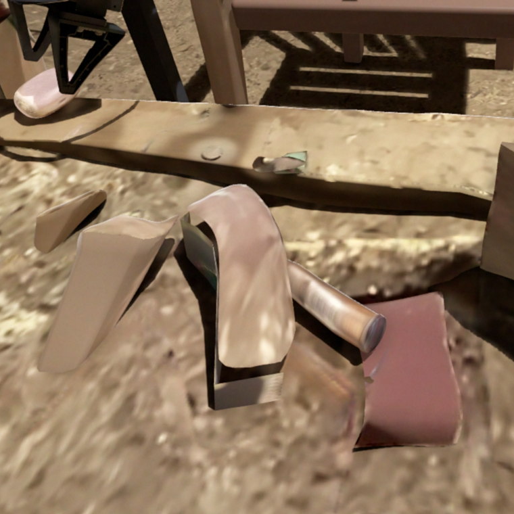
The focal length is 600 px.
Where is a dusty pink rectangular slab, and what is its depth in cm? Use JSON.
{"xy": [417, 376], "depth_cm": 40.7}
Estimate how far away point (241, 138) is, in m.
0.53
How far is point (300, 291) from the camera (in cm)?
43.5
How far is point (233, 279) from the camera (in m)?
0.41
